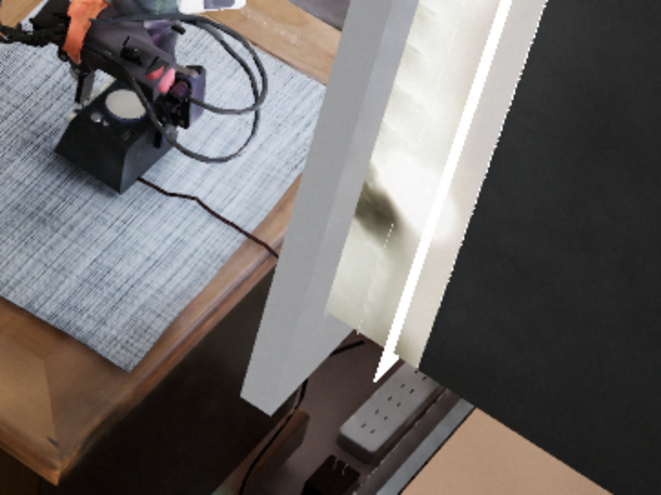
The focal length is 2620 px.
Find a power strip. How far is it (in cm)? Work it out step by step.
Location: (396, 404)
Endpoints: (371, 396), (403, 429)
Size in pixels = √((403 - 371)² + (429 - 396)²) = 46 px
Actual size ≈ 5.6 cm
Distance from the camera = focal length · actual size / size in pixels = 2620 · 5.6 / 46 = 319.0 cm
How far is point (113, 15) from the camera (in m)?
2.355
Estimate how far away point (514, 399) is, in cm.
220.7
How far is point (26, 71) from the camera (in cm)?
260.2
